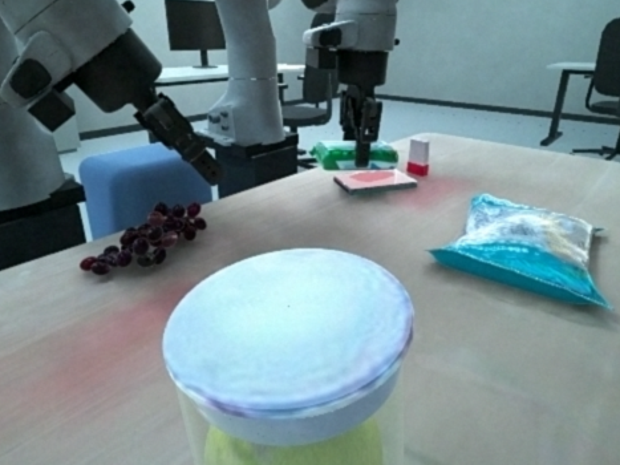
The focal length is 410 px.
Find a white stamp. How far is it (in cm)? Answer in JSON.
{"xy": [417, 149], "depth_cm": 76.0}
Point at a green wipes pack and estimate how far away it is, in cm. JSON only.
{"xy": [329, 158], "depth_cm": 61.7}
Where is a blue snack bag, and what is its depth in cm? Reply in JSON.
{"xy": [537, 258], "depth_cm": 41.2}
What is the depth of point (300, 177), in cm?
75.8
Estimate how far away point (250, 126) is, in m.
0.899
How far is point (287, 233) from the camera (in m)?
0.541
